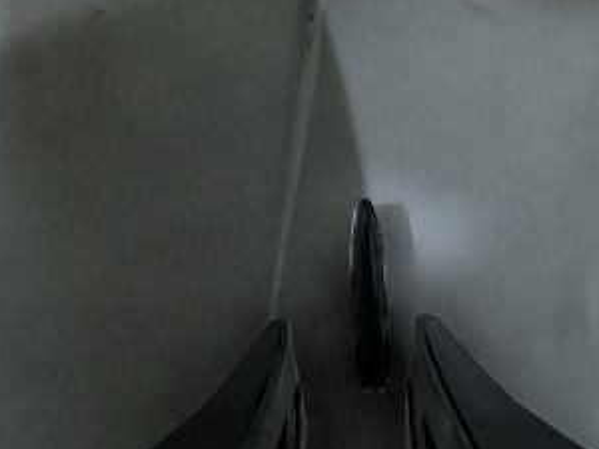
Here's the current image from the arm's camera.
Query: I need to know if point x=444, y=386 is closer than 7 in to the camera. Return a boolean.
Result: True
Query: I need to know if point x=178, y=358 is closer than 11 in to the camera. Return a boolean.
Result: True
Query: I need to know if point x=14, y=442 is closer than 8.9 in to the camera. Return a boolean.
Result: True
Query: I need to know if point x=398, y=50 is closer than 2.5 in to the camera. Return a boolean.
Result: False
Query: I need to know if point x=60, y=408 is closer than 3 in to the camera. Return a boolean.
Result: False
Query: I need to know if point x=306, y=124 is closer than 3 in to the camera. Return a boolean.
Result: False
